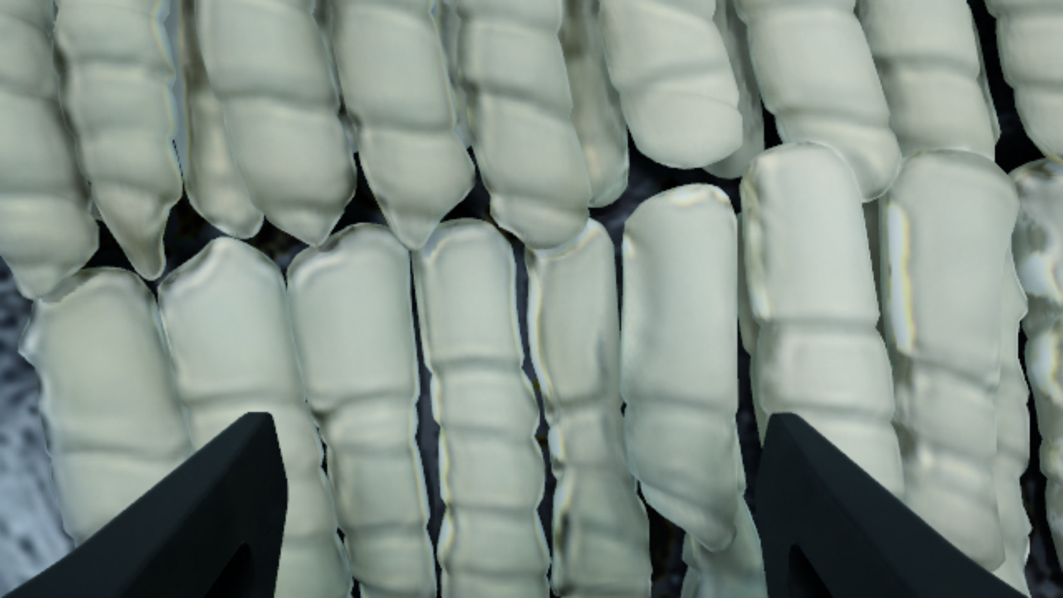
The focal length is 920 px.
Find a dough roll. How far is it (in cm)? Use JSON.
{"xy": [685, 328], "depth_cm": 16.5}
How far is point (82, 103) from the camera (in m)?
0.169
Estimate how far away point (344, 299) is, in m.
0.180
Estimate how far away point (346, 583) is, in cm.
18.1
